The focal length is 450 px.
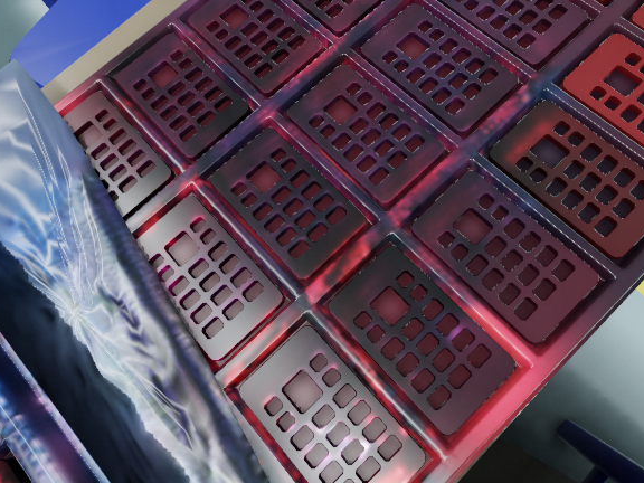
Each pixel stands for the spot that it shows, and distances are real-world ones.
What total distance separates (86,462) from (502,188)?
274 mm

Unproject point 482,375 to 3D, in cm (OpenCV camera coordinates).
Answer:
(9.2, 7.7, 25.1)

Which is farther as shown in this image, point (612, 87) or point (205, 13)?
point (205, 13)

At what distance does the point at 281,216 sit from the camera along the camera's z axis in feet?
0.98

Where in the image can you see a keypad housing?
(163,227)

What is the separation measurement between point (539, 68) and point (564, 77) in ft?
0.06

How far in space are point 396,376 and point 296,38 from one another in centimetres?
25.7

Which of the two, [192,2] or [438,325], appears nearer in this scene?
[438,325]

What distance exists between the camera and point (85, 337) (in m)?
0.28

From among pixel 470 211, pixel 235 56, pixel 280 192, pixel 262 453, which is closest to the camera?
pixel 262 453

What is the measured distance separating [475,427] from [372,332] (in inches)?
3.06

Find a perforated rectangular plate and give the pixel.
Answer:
[455,197]

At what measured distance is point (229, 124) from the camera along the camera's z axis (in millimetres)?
327

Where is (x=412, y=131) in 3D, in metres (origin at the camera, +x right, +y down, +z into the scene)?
(0.062, -0.076, 0.303)

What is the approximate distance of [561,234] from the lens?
26.6 centimetres

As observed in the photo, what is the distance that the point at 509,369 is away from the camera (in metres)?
0.25

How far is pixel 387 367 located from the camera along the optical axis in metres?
0.26

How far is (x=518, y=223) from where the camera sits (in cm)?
27.8

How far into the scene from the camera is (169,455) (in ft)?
0.84
